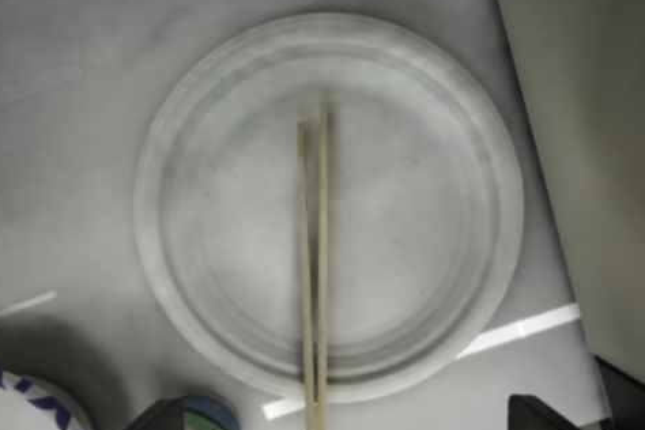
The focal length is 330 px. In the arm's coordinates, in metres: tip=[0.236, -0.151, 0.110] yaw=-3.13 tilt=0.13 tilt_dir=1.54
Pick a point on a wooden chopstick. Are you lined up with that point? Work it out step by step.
Wooden chopstick: pixel (321, 328)
Spot straight below the gripper: (344, 296)
Gap right in the image ≈ -0.014 m
Gap up in the image ≈ -0.015 m
Image right, in the arm's axes = (cos(yaw), sin(yaw)) = (cos(-3.13), sin(-3.13)) = (-1.000, -0.012)
Image up, in the arm's axes = (-sin(yaw), cos(yaw)) = (0.012, -1.000)
Move = gap right × image right + gap up × image up = -0.014 × (-1.000, -0.012) + (-0.015) × (0.012, -1.000) = (0.014, 0.015) m
New position = tip + move = (0.236, -0.151) + (0.014, 0.015) = (0.250, -0.136) m
Distance to move = √(0.014² + 0.015²) = 0.021 m
Lined up (within 0.02 m)? 0.021 ≥ 0.02, so no
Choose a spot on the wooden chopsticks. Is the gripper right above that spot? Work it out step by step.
Wooden chopsticks: pixel (301, 127)
Spot straight below the gripper: (344, 296)
Gap right in the image ≈ -0.026 m
Gap up in the image ≈ 0.105 m
Image right, in the arm's axes = (cos(yaw), sin(yaw)) = (cos(-3.13), sin(-3.13)) = (-1.000, -0.012)
Image up, in the arm's axes = (-sin(yaw), cos(yaw)) = (0.012, -1.000)
Move = gap right × image right + gap up × image up = -0.026 × (-1.000, -0.012) + 0.105 × (0.012, -1.000) = (0.027, -0.105) m
New position = tip + move = (0.236, -0.151) + (0.027, -0.105) = (0.263, -0.256) m
Distance to move = √(0.027² + (-0.105)²) = 0.108 m
Lined up (within 0.02 m)? 0.108 ≥ 0.02, so no
